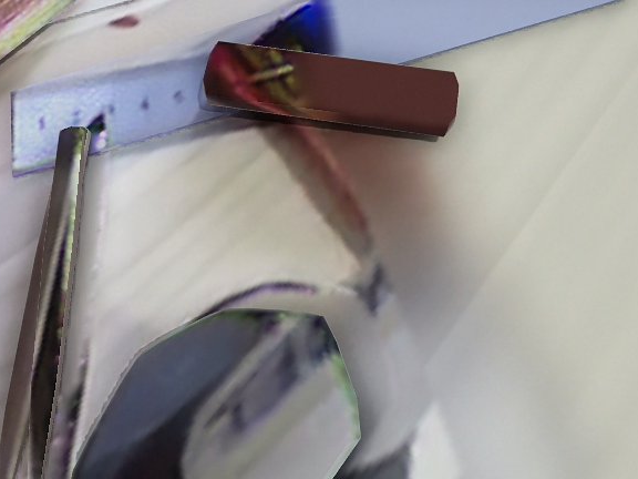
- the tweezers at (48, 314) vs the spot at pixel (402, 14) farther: The spot at pixel (402, 14)
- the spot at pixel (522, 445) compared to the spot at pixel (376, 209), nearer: The spot at pixel (522, 445)
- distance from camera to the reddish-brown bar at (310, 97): 14 cm
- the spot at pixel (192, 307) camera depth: 13 cm
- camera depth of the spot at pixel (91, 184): 15 cm
